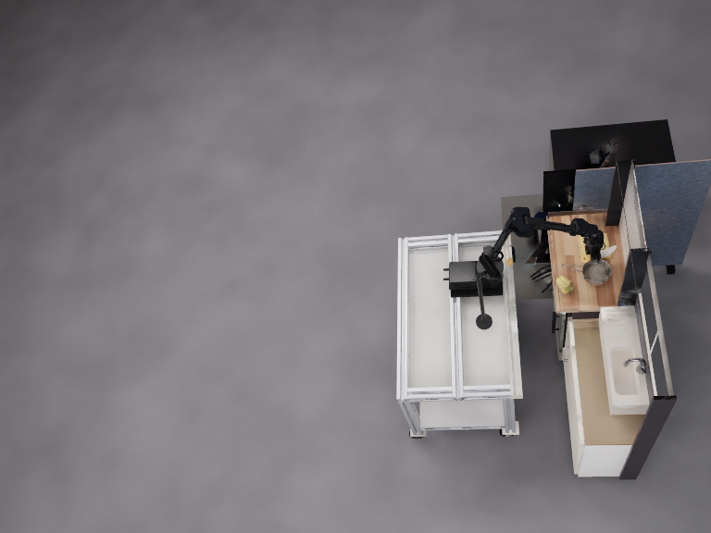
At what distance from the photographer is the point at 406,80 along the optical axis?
4023 mm

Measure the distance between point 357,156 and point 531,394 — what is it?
4.997 ft

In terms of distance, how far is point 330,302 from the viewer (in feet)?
11.35

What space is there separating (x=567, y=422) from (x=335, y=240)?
53.88 inches

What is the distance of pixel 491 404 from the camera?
2875 millimetres

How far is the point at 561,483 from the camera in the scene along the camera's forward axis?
2.87 metres

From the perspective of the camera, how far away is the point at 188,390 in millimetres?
3388

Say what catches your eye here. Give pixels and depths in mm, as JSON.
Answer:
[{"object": "silver metal pot", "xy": [598, 271], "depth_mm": 2685}]

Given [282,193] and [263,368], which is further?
[282,193]

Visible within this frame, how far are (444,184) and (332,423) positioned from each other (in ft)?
4.23

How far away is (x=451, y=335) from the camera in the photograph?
2.68m

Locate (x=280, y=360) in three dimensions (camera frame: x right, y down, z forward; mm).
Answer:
(-337, 425, 3365)

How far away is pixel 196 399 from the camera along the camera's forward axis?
132.17 inches

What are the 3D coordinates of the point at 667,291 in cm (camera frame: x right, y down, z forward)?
(132.5, 10.4, 315.3)

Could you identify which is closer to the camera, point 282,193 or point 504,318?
point 504,318

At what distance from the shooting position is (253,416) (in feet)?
10.70

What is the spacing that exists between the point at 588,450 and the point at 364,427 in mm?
966

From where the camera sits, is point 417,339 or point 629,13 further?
point 629,13
